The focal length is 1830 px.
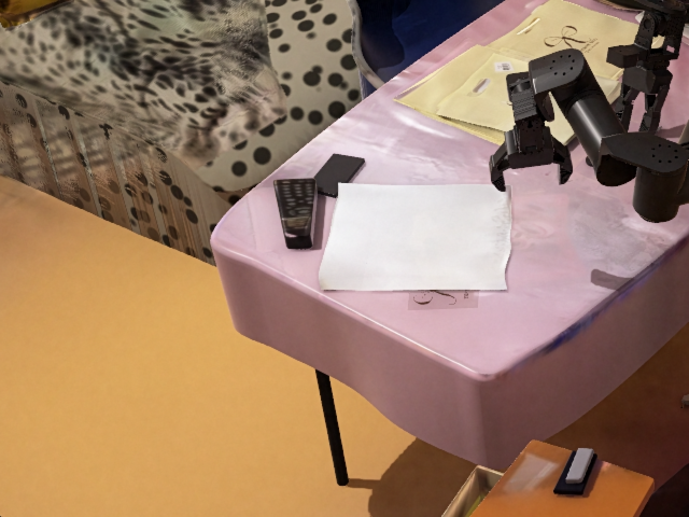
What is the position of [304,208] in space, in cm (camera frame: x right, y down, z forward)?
(-7.9, -9.9, 359.7)

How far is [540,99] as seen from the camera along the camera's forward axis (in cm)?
305.1

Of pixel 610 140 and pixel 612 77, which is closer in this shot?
pixel 610 140

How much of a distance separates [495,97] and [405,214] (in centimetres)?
40.9

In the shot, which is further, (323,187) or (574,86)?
(323,187)

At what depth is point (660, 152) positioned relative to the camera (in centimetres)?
288.7

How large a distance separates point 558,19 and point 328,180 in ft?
2.40

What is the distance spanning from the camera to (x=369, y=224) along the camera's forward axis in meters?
3.58

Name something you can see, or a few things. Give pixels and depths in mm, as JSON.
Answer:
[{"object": "flat black slab", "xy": [339, 166], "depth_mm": 3735}, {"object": "light grey bar", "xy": [573, 471], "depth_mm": 3049}, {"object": "black remote control", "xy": [296, 211], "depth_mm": 3592}, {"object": "translucent bow sticker", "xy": [441, 297], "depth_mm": 3375}, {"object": "white paper sheet", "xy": [381, 232], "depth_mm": 3555}]

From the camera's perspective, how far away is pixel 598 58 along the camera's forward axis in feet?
12.88

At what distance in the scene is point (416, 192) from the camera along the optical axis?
364.1cm

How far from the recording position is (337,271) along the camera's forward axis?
3.47 meters

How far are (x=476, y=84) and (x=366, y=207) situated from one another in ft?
1.47

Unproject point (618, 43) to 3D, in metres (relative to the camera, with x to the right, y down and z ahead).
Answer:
(0.594, -0.466, 3.964)

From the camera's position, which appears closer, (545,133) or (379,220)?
(545,133)

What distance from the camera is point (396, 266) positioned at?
3463 mm

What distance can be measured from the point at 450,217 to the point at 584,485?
0.72 m

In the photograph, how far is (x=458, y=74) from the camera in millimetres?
3943
